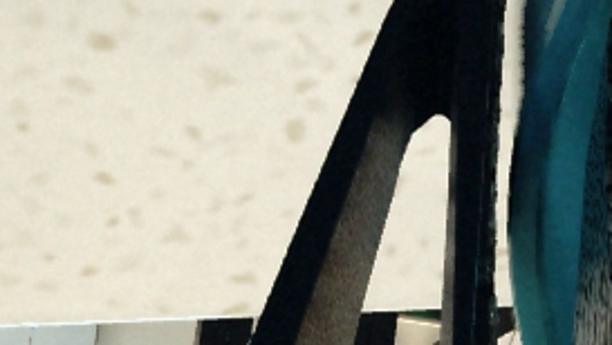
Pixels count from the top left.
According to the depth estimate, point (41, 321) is 25.5cm from the camera.
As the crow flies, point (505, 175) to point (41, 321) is 7.9cm.
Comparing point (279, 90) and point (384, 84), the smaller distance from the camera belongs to point (384, 84).
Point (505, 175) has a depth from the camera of 23.5cm.
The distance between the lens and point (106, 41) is 22.2cm.
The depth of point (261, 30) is 22.1cm.
